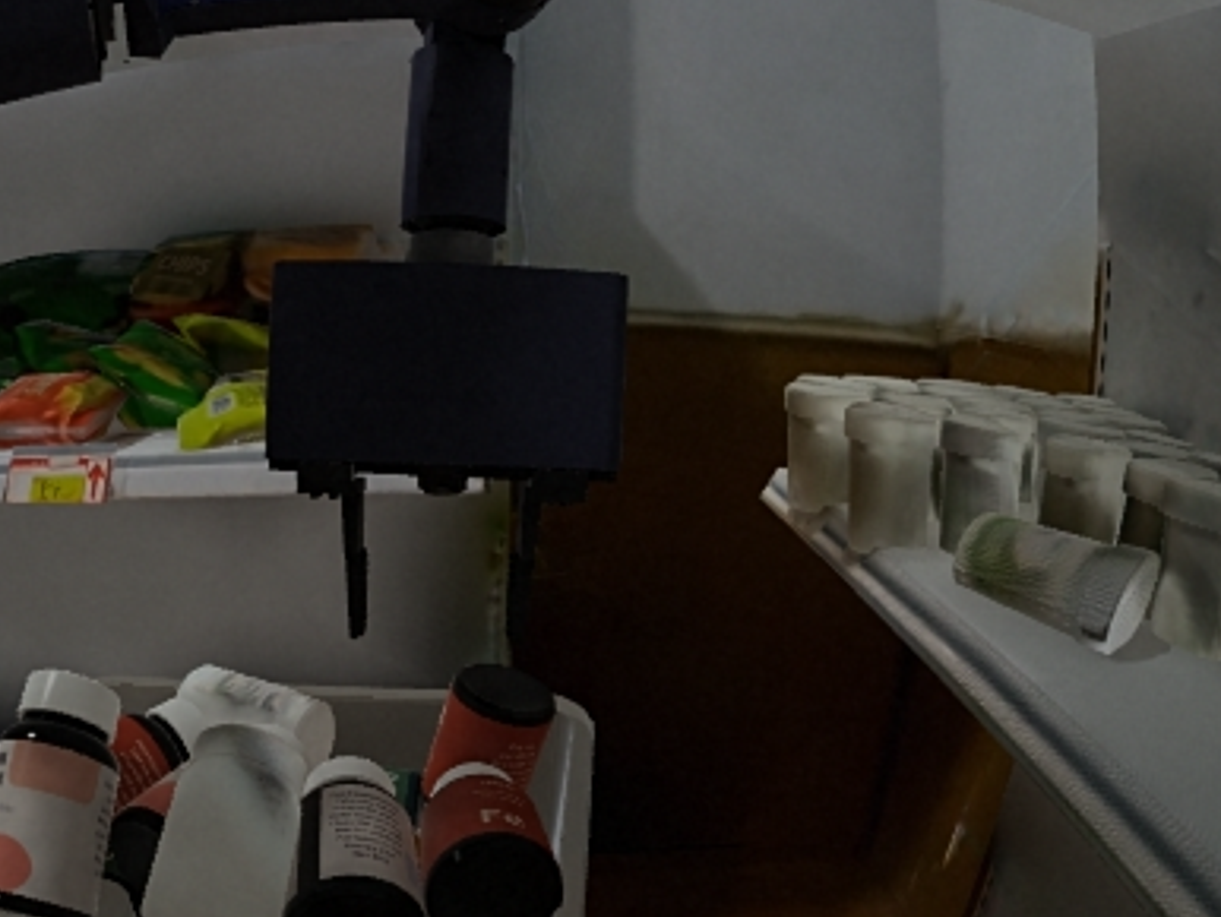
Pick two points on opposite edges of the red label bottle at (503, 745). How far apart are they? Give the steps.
True span ≈ 5.7 cm
Endpoints: (439, 726), (540, 756)
Apparent span = √((540 − 439)² + (756 − 726)²) = 105 px
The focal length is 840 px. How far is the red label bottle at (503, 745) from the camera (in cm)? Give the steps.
Distance from the camera = focal length × true span / apparent span = 840 × 5.7 / 105 = 45.6 cm
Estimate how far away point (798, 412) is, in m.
0.448
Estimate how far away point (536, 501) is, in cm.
34.6
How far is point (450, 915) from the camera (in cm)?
32.4
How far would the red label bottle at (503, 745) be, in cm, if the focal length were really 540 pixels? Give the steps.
Distance from the camera = focal length × true span / apparent span = 540 × 5.7 / 105 = 29.3 cm
